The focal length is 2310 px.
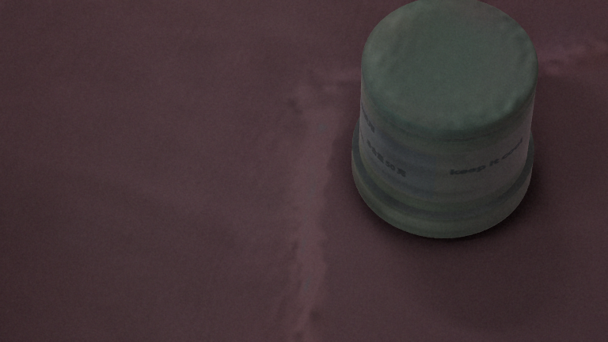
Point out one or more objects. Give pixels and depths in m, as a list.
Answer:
- pale green container [499, 178]: 0.657 m

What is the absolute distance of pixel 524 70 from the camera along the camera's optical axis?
0.64 m

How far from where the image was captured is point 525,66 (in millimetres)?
644

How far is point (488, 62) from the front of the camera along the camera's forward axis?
25.39 inches

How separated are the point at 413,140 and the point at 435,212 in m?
0.03

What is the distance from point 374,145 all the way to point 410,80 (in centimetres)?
2.4

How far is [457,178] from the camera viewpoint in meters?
0.65

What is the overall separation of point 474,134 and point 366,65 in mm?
37

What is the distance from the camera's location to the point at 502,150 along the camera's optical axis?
2.119 ft

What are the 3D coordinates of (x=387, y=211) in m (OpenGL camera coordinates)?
(0.024, -0.012, -0.668)

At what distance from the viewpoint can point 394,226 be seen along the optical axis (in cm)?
67.1

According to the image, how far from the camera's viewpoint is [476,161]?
64.4 centimetres

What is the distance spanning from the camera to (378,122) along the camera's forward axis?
645mm

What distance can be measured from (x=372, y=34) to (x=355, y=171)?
4.5cm

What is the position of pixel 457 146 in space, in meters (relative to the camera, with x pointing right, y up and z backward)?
(0.042, 0.007, -0.637)
